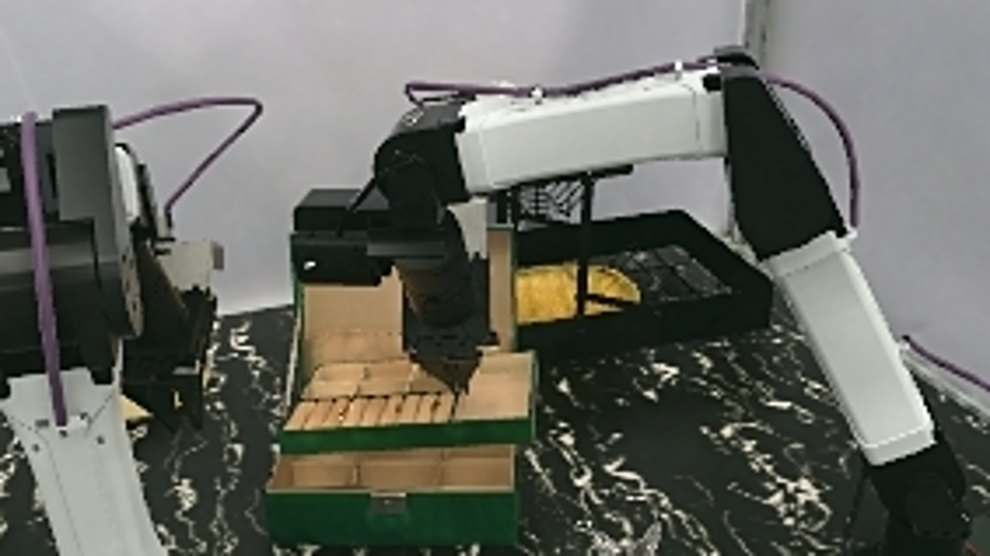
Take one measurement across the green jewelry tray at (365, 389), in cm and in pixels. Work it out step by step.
Actual size: about 21.7 cm
Opposite edges: (290, 411), (534, 396)
Size in pixels = sqrt((534 - 290)^2 + (411 - 396)^2) = 244 px
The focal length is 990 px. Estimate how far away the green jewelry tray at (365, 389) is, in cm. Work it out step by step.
Distance = focal length * actual size / size in pixels = 990 * 21.7 / 244 = 88.0 cm
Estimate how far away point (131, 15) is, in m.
1.187
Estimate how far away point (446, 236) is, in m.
0.732
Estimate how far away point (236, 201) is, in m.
1.326
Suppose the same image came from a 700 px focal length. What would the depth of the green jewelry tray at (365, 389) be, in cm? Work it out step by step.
Distance = focal length * actual size / size in pixels = 700 * 21.7 / 244 = 62.3 cm
